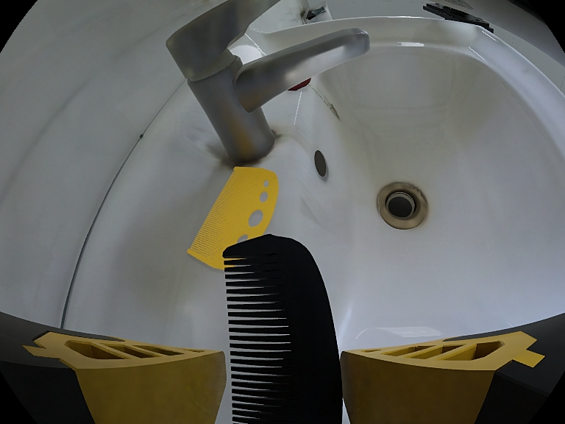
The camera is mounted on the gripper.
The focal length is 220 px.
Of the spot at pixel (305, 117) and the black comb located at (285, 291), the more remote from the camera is the spot at pixel (305, 117).
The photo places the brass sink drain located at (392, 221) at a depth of 0.248 m.
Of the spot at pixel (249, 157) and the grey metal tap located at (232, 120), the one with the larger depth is the spot at pixel (249, 157).
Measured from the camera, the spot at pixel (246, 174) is 0.184 m away.
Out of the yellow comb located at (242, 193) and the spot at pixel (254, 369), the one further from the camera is the yellow comb located at (242, 193).
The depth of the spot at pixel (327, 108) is 0.276 m.
